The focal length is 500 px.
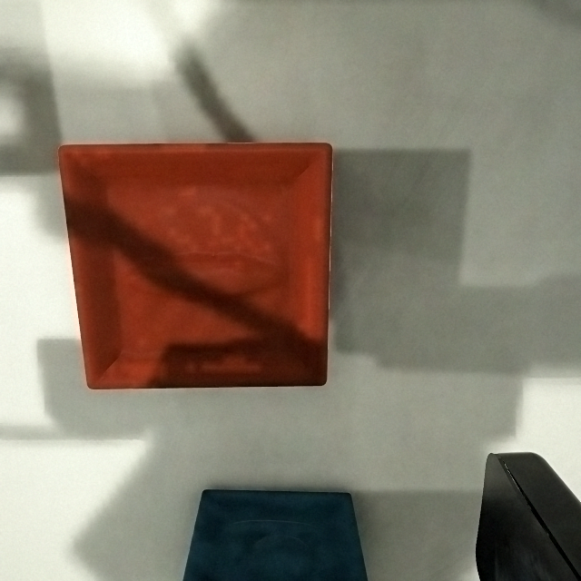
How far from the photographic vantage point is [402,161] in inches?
5.95

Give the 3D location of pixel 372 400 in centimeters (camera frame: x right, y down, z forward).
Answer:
(2.9, 3.8, 17.4)

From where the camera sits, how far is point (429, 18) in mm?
140

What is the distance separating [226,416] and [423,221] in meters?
0.09

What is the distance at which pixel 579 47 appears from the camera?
0.469 ft

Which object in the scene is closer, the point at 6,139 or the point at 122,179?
the point at 122,179

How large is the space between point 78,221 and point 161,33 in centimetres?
7.1

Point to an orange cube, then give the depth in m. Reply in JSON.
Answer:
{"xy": [220, 232], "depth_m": 0.104}

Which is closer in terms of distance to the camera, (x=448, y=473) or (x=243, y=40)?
(x=243, y=40)

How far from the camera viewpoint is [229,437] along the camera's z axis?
17.7 centimetres

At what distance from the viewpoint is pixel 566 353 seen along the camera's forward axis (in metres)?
0.17

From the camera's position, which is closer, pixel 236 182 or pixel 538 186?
pixel 236 182

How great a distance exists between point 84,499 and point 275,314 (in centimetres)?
12.5

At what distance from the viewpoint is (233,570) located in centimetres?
15.1

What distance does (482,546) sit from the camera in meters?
0.07

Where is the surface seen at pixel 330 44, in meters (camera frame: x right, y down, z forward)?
(0.011, -0.070, 0.142)

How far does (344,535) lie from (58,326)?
11.6 centimetres

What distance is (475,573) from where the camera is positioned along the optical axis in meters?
0.20
